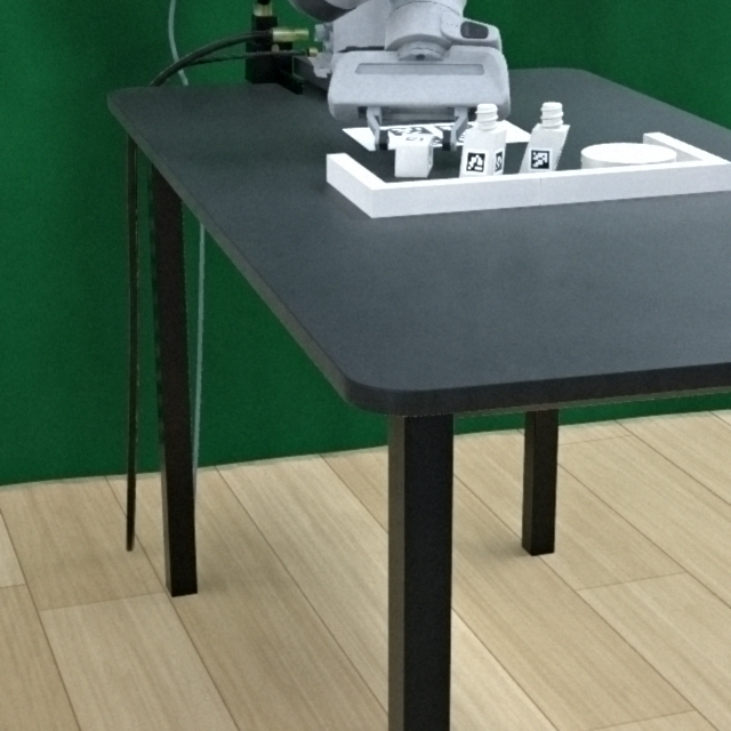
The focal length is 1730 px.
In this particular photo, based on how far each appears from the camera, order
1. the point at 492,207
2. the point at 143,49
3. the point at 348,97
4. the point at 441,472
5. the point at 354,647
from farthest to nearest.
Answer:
1. the point at 143,49
2. the point at 354,647
3. the point at 348,97
4. the point at 492,207
5. the point at 441,472

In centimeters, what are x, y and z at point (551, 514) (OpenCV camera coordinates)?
(28.5, 22.9, 266.1)

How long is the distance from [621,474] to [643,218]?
4.454 feet

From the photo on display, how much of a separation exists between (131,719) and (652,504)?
1031mm

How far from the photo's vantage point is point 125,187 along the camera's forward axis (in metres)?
2.813

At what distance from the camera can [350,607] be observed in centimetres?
251.6

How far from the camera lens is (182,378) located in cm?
244.5

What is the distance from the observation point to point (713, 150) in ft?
6.511

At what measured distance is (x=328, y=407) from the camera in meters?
3.036

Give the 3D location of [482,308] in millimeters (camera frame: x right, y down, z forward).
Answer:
(95, -46, 1400)

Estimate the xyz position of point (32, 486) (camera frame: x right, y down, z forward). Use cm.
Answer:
(-56.7, 20.5, 295.1)

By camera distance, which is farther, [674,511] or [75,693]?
[674,511]

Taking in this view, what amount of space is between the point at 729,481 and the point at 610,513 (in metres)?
0.257

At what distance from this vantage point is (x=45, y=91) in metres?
2.731

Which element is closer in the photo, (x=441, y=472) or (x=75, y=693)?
(x=441, y=472)

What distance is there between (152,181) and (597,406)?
3.782 feet

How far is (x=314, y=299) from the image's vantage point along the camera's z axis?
4.682 ft

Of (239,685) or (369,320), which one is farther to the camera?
(239,685)

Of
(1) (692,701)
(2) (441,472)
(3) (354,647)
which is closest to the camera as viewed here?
(2) (441,472)

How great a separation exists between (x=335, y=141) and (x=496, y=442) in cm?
119.2

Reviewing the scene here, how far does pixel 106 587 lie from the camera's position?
258.0 cm

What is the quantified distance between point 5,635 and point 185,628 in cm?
25.3

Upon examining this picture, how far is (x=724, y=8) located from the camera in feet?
9.883
